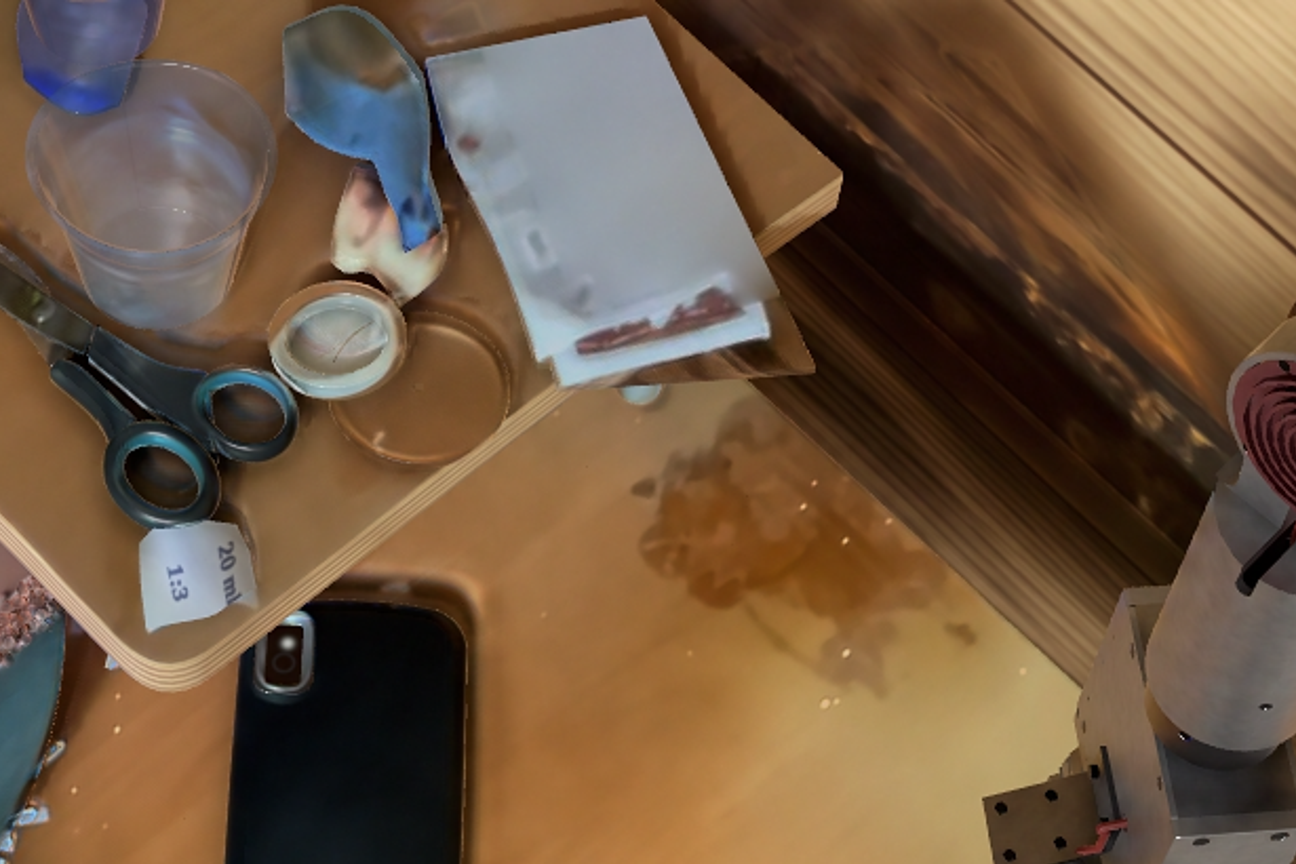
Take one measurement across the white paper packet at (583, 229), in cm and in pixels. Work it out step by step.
Physical size ~ 8.6 cm
Edges: (501, 264), (722, 172)
Size in the image = sqrt((722 - 501)**2 + (264 - 172)**2) = 239 px
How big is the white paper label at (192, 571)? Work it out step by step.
Physical size ~ 3.5 cm
Edges: (141, 581), (250, 560)
Size in the image = sqrt((250 - 141)**2 + (581 - 560)**2) = 111 px
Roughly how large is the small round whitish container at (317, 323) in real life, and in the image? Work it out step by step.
Physical size ~ 4.5 cm
Edges: (267, 340), (406, 340)
Size in the image = 406 - 267 = 139 px
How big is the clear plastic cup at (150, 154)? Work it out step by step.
Physical size ~ 8.4 cm
Edges: (103, 65), (225, 294)
Size in the image = sqrt((225 - 103)**2 + (294 - 65)**2) = 259 px
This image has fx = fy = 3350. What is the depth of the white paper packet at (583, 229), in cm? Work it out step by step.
Depth = focal length * physical size / size in the image = 3350 * 8.6 / 239 = 120.5 cm
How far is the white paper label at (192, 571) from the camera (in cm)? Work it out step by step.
Depth = focal length * physical size / size in the image = 3350 * 3.5 / 111 = 105.6 cm
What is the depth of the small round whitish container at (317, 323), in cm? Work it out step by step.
Depth = focal length * physical size / size in the image = 3350 * 4.5 / 139 = 108.5 cm
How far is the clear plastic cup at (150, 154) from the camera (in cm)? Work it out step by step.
Depth = focal length * physical size / size in the image = 3350 * 8.4 / 259 = 108.6 cm
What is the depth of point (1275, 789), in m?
0.955
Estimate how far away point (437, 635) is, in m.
1.223
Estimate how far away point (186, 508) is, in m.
1.058
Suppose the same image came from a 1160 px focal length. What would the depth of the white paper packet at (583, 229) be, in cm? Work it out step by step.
Depth = focal length * physical size / size in the image = 1160 * 8.6 / 239 = 41.7 cm
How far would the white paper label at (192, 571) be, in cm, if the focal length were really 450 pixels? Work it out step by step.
Depth = focal length * physical size / size in the image = 450 * 3.5 / 111 = 14.2 cm
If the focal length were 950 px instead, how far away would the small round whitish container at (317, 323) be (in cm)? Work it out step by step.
Depth = focal length * physical size / size in the image = 950 * 4.5 / 139 = 30.8 cm
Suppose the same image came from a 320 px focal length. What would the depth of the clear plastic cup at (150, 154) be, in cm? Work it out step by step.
Depth = focal length * physical size / size in the image = 320 * 8.4 / 259 = 10.4 cm
